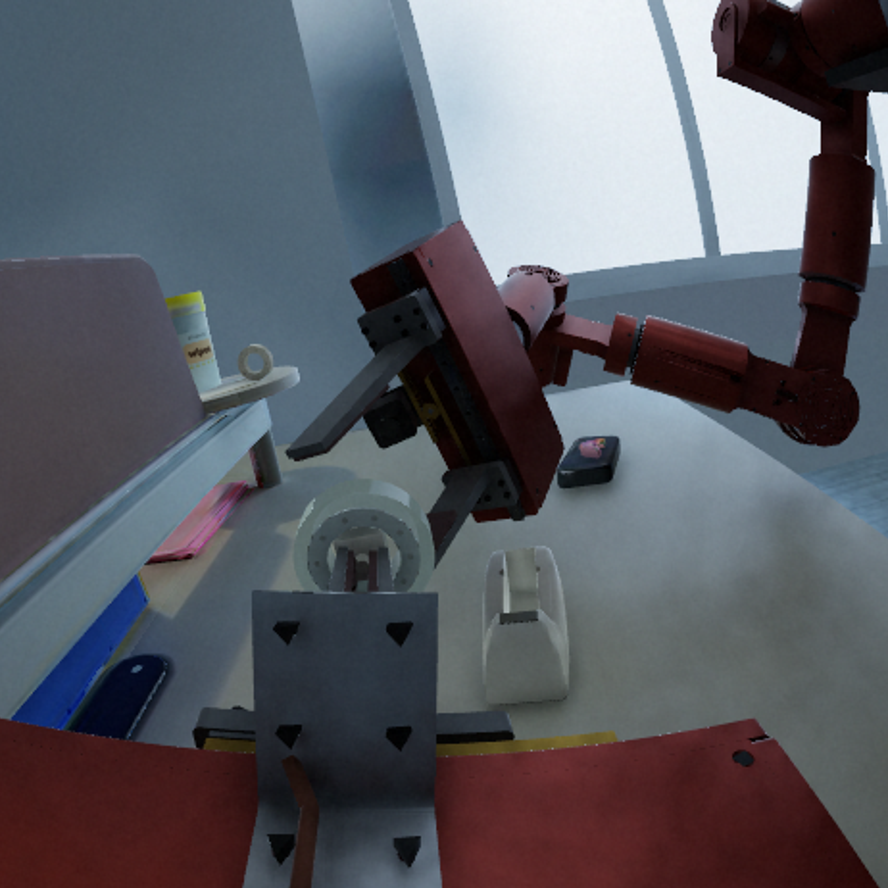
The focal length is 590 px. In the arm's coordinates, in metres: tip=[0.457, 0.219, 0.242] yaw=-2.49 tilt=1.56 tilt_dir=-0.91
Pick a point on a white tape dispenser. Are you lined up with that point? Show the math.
White tape dispenser: at (518, 600)
Spot straight below the gripper: (429, 822)
Gap right in the image ≈ 0.076 m
Gap up in the image ≈ 0.162 m
Image right, in the arm's axes = (cos(yaw), sin(yaw)) = (cos(-2.49), sin(-2.49)) = (-0.795, -0.606)
Image up, in the arm's axes = (-sin(yaw), cos(yaw)) = (0.606, -0.795)
Move = gap right · image right + gap up · image up = 0.076 · (-0.795, -0.606) + 0.162 · (0.606, -0.795) = (0.038, -0.175) m
New position = tip + move = (0.457, 0.219) + (0.038, -0.175) = (0.495, 0.044) m
Length of the move = √(0.038² + (-0.175)²) = 0.179 m
Lined up (within 0.02 m)? 0.179 ≥ 0.02, so no
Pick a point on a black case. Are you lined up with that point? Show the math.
Black case: at (585, 469)
Spot straight below the gripper: (429, 822)
Gap right in the image ≈ 0.192 m
Gap up in the image ≈ 0.358 m
Image right, in the arm's axes = (cos(yaw), sin(yaw)) = (cos(-2.49), sin(-2.49)) = (-0.795, -0.606)
Image up, in the arm's axes = (-sin(yaw), cos(yaw)) = (0.606, -0.795)
Move = gap right · image right + gap up · image up = 0.192 · (-0.795, -0.606) + 0.358 · (0.606, -0.795) = (0.064, -0.401) m
New position = tip + move = (0.457, 0.219) + (0.064, -0.401) = (0.521, -0.182) m
Length of the move = √(0.064² + (-0.401)²) = 0.406 m
Lined up (within 0.02 m)? 0.406 ≥ 0.02, so no
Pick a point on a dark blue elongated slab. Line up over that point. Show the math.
Dark blue elongated slab: at (127, 687)
Spot straight below the gripper: (429, 822)
Gap right in the image ≈ -0.217 m
Gap up in the image ≈ 0.141 m
Image right, in the arm's axes = (cos(yaw), sin(yaw)) = (cos(-2.49), sin(-2.49)) = (-0.795, -0.606)
Image up, in the arm's axes = (-sin(yaw), cos(yaw)) = (0.606, -0.795)
Move = gap right · image right + gap up · image up = -0.217 · (-0.795, -0.606) + 0.141 · (0.606, -0.795) = (0.258, 0.019) m
New position = tip + move = (0.457, 0.219) + (0.258, 0.019) = (0.715, 0.238) m
Length of the move = √(0.258² + 0.019²) = 0.259 m
Lined up before moving (within 0.02 m)? 0.259 ≥ 0.02, so no
